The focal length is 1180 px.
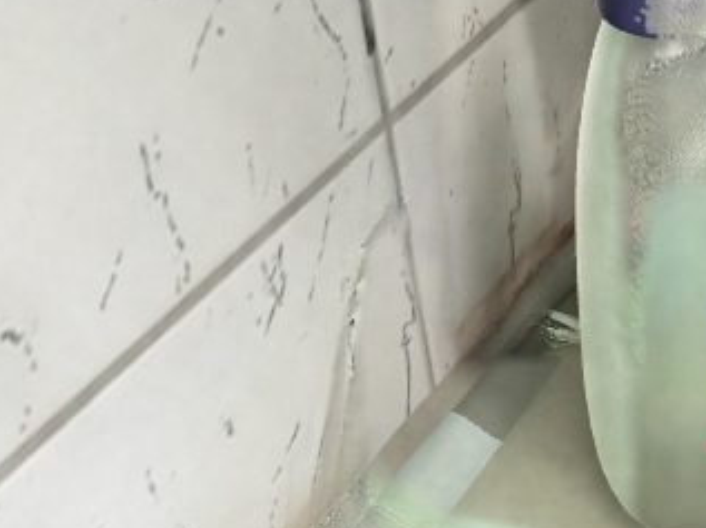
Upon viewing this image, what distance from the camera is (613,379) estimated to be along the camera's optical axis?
400mm

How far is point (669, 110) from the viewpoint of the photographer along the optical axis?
1.166 feet

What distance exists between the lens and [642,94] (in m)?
0.358

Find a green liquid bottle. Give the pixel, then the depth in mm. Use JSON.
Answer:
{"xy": [669, 123], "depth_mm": 356}

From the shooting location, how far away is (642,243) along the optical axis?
1.211 ft

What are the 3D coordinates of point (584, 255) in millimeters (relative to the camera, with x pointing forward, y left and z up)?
(405, -81, 3)

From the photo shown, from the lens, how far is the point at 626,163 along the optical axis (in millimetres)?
365

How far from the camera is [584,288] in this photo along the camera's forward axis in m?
0.414

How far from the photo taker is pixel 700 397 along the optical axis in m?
0.381

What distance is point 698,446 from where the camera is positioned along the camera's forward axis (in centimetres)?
39.1
